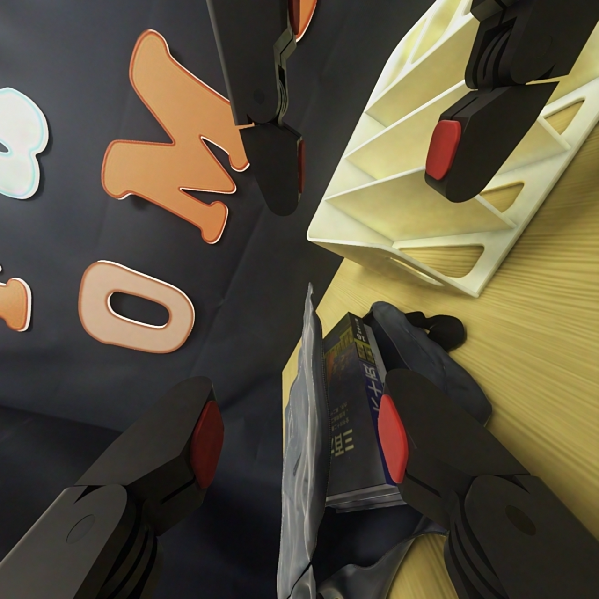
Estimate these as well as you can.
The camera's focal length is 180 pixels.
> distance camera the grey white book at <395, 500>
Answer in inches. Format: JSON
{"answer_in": 7.8}
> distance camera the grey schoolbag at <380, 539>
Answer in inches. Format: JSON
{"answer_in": 7.9}
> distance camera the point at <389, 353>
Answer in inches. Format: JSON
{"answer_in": 11.8}
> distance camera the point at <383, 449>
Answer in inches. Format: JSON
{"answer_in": 4.1}
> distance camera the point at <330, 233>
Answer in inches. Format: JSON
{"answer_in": 15.8}
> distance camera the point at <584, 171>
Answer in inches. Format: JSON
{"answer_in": 7.0}
